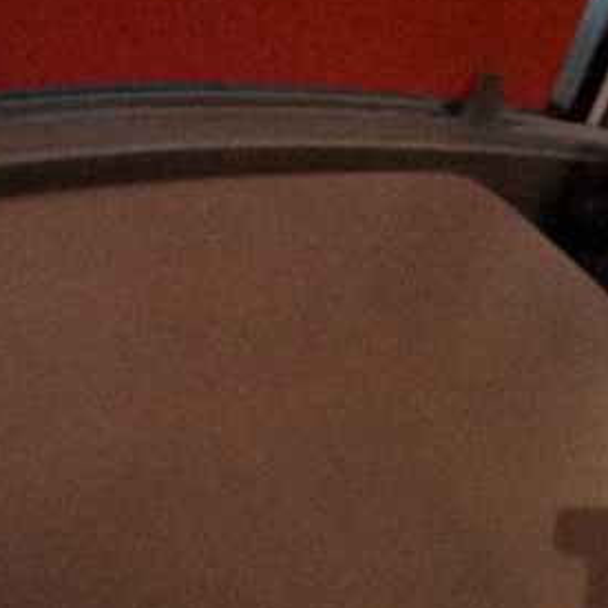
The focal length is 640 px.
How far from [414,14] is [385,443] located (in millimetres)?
474

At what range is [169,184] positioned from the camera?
55.5cm

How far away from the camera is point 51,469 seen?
11.80 inches

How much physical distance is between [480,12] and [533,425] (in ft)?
1.596

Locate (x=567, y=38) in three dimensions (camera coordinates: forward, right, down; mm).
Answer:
(754, 345, -355)

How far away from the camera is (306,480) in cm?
33.5

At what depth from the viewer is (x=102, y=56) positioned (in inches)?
20.02

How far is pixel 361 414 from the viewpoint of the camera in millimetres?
385

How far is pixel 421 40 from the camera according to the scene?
25.94 inches

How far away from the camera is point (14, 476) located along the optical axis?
290 millimetres

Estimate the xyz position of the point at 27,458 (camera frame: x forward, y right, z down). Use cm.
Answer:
(30.1, -14.2, 7.7)

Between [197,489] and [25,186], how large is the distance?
1.100ft

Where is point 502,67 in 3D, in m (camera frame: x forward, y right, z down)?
(0.739, 0.246, -0.296)

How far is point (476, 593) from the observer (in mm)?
301

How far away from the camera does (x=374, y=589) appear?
0.291 metres
